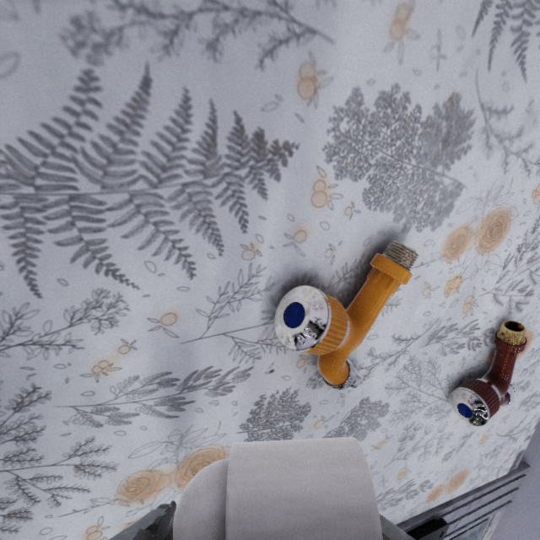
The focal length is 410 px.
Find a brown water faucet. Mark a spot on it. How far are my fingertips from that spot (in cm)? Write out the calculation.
Where the fingertips would meet: pixel (260, 502), depth ≈ 11.4 cm
Brown water faucet: pixel (496, 389), depth ≈ 39.5 cm
Ahead = object depth − fingertip depth = 39.5 − 11.4 = 28.1 cm
Right of the fingertips ≈ 22.3 cm
Down from the fingertips ≈ 5.0 cm
Distance = √(ahead² + right² + down²) = √(28.1² + 22.3² + 5.0²) = 36.2 cm
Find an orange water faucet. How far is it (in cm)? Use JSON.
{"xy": [297, 318], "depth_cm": 23.0}
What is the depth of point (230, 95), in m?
0.189
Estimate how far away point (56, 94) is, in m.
0.157
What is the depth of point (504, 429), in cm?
51.9
